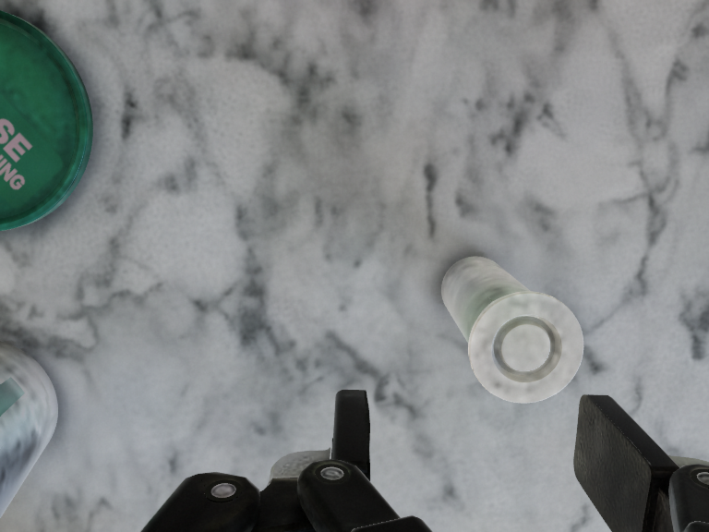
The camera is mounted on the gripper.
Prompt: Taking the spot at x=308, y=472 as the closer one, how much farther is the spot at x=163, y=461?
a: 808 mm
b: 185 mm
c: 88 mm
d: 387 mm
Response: b

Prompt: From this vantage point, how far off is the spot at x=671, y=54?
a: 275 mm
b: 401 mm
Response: a

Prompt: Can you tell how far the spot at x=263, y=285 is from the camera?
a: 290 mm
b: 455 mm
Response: a

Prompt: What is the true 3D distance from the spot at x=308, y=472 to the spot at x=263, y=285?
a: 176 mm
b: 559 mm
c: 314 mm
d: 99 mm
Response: a

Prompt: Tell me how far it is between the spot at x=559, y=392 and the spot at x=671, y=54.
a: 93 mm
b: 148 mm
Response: b

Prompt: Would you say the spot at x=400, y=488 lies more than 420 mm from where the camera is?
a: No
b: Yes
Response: a

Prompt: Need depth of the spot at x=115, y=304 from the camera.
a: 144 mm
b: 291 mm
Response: b

